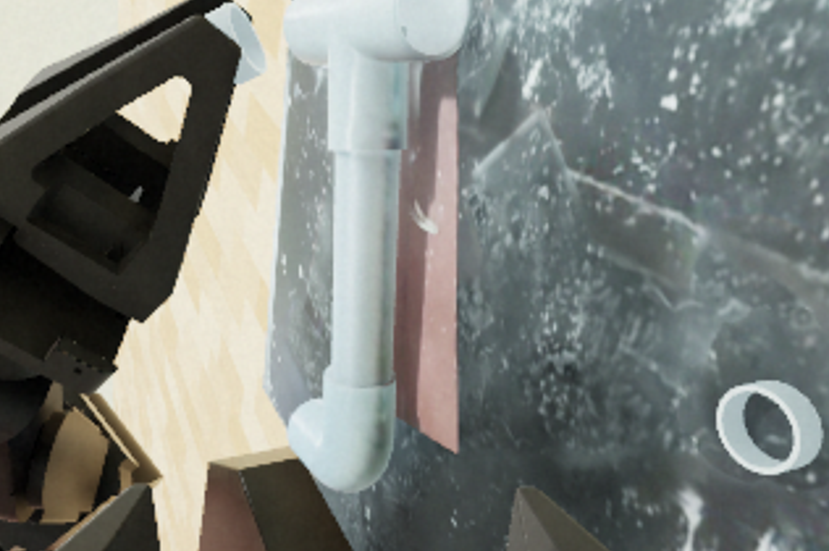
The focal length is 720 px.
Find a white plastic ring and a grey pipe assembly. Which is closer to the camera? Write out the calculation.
White plastic ring: at (741, 447), depth ~ 17.3 cm
Grey pipe assembly: at (365, 211), depth ~ 30.0 cm
Compare the depths: 17.3 < 30.0
Answer: white plastic ring
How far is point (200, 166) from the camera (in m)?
0.20
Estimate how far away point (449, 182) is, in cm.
28.1
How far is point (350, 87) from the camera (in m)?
0.29
